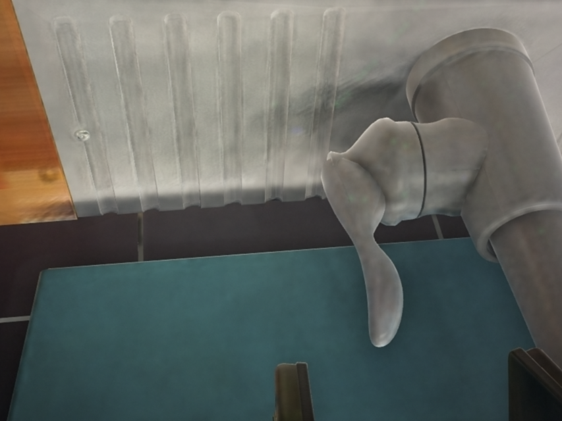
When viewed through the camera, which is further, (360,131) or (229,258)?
(360,131)

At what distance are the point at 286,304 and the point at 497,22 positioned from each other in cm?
12.6

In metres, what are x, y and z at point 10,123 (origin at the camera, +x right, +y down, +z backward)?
(-0.101, -0.033, -0.269)

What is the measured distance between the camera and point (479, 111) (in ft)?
0.802

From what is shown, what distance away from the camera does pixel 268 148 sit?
30.0cm

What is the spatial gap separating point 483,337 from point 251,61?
0.127 meters

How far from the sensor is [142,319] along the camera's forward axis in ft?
0.816

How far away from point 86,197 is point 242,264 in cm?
8.5

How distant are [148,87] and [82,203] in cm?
7.3

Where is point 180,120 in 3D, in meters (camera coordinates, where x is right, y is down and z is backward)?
(-0.039, -0.035, -0.282)

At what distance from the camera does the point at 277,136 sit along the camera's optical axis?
11.65 inches

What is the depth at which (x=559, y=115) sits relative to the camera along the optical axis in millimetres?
304

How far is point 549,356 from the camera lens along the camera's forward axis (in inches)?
8.05

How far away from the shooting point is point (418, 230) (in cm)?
32.0

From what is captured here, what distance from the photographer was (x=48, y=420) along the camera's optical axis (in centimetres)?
22.2

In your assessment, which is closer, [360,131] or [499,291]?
[499,291]

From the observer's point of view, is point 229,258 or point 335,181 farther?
point 229,258

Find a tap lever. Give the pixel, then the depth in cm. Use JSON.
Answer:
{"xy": [355, 175], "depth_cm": 23.6}
